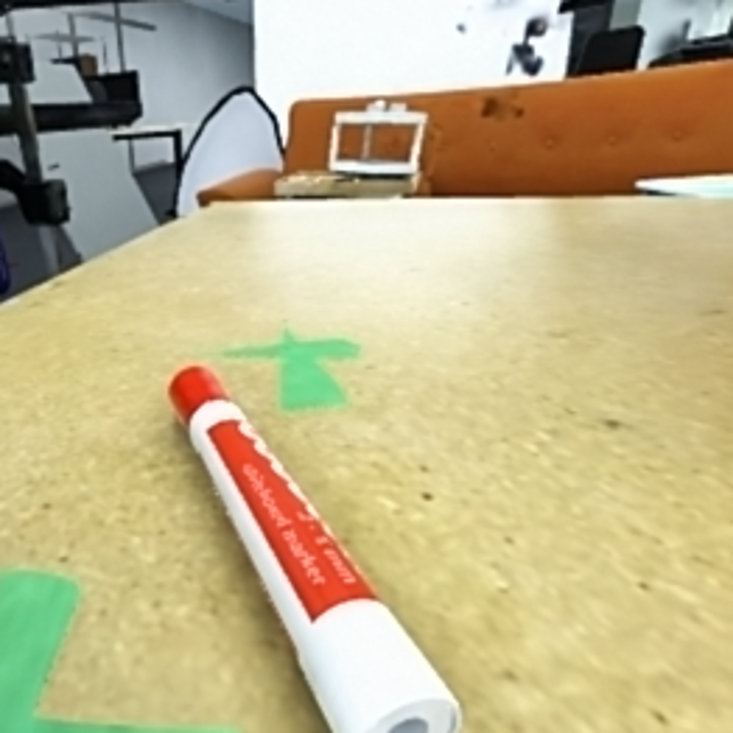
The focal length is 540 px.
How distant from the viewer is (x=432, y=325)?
10.52 inches

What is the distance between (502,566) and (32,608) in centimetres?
10.2

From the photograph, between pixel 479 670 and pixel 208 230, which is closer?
pixel 479 670

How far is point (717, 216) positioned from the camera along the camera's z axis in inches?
19.24

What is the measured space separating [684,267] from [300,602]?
325mm

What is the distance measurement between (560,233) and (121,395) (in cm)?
34.2

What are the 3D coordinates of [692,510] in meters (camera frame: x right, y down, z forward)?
(0.065, 0.032, 0.168)

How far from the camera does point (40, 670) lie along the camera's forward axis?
9.0cm

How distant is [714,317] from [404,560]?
21.2 cm

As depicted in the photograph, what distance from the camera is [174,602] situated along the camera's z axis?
0.11 metres

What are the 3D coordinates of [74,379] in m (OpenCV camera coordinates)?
(-0.120, 0.005, 0.190)

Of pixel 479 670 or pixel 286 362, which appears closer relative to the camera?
pixel 479 670

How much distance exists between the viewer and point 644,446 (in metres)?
0.19

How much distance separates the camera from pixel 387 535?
14.1 centimetres

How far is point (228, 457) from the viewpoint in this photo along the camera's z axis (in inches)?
5.19

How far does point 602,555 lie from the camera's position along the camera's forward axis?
0.15 meters
